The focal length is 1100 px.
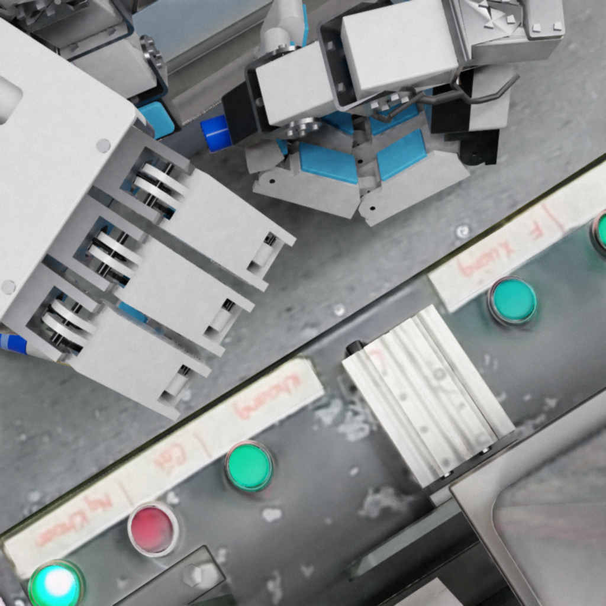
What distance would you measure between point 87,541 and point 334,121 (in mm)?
263

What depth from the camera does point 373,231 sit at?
2.307ft

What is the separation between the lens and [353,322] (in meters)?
0.612

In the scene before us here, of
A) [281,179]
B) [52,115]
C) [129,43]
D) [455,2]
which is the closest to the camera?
[52,115]

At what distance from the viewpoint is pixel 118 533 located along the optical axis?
599mm

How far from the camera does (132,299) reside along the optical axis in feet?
1.366

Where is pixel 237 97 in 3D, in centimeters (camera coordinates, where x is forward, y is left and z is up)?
(50.5, 3.0, 9.4)

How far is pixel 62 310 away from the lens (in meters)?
0.408

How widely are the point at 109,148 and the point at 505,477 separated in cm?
24.7

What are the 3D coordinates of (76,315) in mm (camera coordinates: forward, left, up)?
(410, 84, -4)

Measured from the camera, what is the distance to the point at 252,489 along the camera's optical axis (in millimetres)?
588

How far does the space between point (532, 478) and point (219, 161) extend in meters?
0.570

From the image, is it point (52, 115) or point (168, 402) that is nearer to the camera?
point (52, 115)

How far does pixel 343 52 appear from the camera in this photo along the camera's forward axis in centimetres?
48.5

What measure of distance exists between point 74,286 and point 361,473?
0.242m

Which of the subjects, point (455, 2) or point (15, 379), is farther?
point (15, 379)

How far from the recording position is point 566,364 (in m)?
0.597
